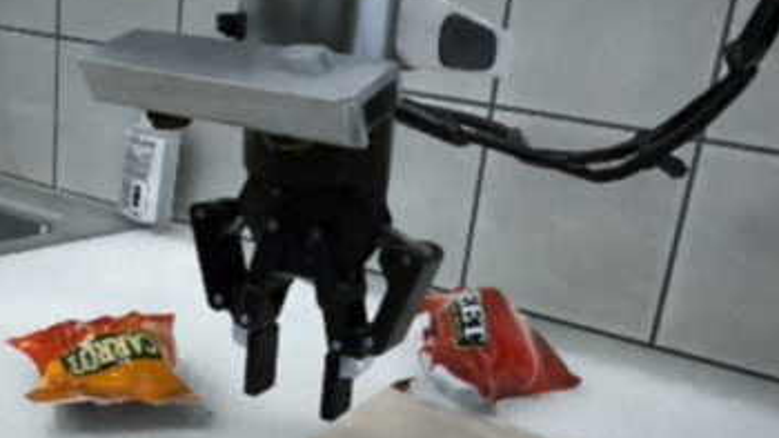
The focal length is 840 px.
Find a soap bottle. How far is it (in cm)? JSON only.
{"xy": [152, 207], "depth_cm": 100.0}
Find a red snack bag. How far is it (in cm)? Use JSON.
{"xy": [499, 345], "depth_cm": 63.0}
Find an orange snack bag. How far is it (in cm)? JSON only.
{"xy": [70, 374], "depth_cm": 50.8}
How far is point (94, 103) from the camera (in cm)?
109.0
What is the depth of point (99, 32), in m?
1.064
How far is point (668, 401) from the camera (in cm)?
69.3
